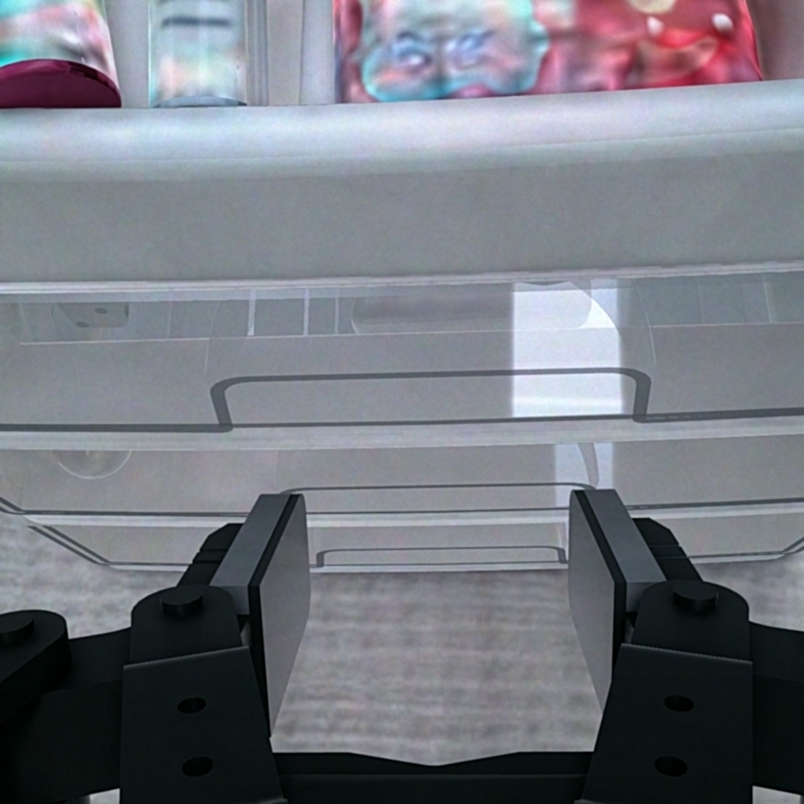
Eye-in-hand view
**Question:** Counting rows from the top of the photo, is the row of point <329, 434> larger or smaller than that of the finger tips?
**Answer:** smaller

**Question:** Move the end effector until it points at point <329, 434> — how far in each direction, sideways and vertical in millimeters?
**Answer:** left by 20 mm, up by 14 mm

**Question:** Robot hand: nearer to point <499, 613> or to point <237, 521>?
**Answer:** point <237, 521>

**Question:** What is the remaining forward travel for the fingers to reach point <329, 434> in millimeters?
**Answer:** 20 mm

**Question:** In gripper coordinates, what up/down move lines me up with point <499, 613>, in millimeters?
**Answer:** down by 70 mm

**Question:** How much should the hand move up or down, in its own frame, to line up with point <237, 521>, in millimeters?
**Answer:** down by 23 mm

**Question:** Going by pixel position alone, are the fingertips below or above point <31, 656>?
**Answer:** above

